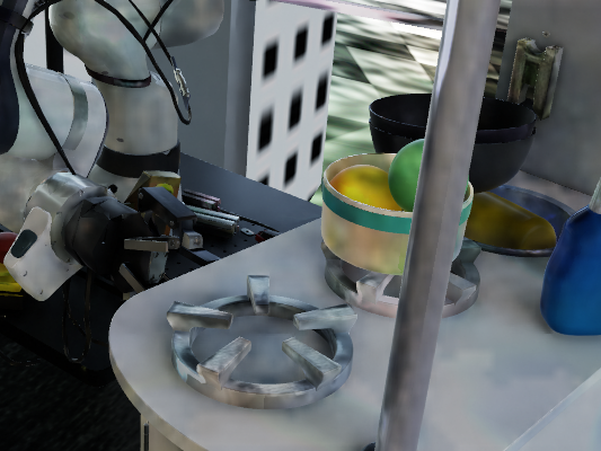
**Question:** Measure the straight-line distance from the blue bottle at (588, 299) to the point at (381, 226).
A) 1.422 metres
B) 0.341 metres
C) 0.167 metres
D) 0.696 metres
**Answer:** C

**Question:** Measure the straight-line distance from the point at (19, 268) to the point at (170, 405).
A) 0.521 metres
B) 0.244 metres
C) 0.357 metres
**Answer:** C

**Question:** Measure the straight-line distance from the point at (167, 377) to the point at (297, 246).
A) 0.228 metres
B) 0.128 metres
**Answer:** A

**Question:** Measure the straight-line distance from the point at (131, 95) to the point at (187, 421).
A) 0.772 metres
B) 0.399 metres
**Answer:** A

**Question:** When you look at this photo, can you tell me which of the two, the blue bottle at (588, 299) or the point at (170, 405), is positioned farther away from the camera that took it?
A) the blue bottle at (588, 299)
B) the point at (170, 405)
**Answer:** A

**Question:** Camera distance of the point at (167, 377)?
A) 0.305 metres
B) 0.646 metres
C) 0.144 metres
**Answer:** B

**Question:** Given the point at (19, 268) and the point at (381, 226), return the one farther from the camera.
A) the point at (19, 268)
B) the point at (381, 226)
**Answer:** A

